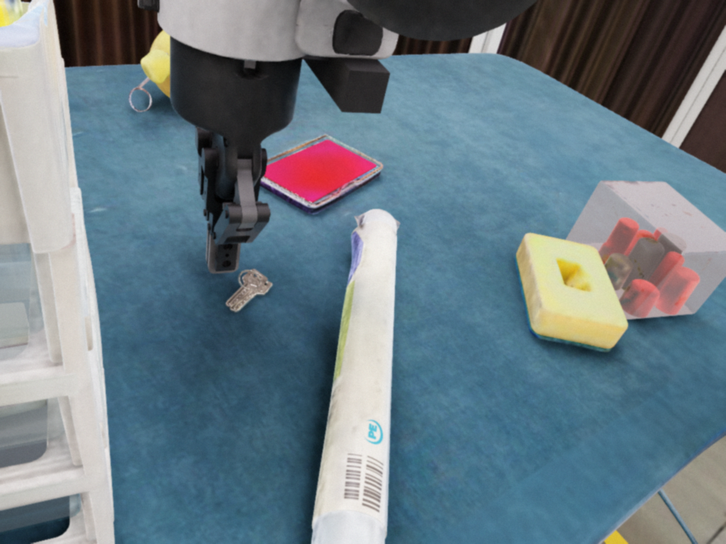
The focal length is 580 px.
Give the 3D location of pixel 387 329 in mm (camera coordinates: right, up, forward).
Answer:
(17, -39, 392)

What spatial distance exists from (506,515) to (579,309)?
0.183 m

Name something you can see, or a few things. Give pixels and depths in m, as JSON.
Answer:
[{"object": "flat red case", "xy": [344, 168], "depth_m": 0.597}, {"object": "silver keys", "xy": [254, 285], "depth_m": 0.444}, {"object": "long white cylinder", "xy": [360, 357], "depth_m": 0.362}, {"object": "yellow block", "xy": [551, 287], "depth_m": 0.471}, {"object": "yellow plush toy", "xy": [161, 51], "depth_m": 0.570}]

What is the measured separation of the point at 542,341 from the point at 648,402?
0.289 feet

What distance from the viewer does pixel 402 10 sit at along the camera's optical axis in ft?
0.695

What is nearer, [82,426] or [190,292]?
[82,426]

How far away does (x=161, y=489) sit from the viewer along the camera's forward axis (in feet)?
1.020

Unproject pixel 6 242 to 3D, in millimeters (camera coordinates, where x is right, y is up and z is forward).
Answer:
(-102, 8, 167)

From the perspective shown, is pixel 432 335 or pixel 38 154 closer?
pixel 38 154

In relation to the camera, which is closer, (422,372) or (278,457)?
(278,457)

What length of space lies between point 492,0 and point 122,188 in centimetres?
40.4

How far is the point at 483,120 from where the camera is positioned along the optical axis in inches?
31.61

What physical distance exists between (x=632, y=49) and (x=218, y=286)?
1.045 metres

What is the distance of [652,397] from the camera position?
17.37 inches

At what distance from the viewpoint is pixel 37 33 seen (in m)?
0.139

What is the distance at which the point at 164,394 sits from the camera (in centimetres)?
35.8

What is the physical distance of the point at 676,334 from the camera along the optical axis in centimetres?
50.9

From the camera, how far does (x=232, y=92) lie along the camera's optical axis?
0.316 metres
